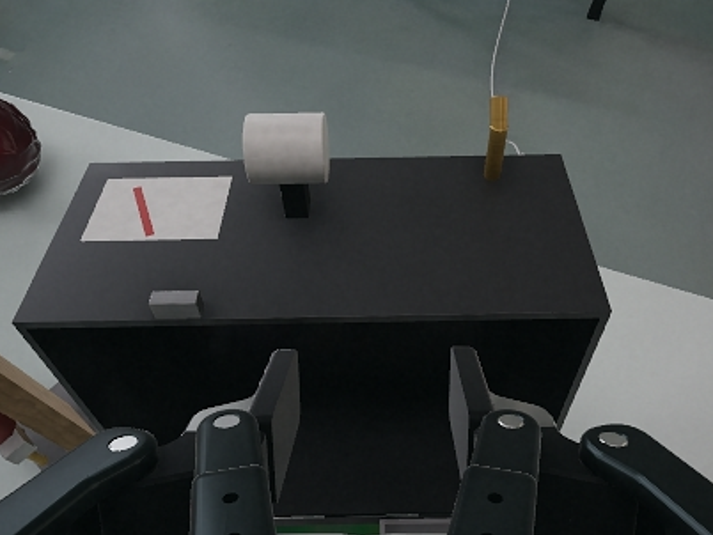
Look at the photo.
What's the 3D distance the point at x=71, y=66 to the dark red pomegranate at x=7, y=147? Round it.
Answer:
1.4 meters
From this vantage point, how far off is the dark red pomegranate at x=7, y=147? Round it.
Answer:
0.4 meters
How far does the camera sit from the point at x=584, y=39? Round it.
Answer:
1.6 meters
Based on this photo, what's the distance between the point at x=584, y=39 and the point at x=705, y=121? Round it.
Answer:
0.4 meters
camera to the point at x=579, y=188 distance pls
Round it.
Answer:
1.4 meters
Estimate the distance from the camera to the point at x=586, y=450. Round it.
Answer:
0.1 meters
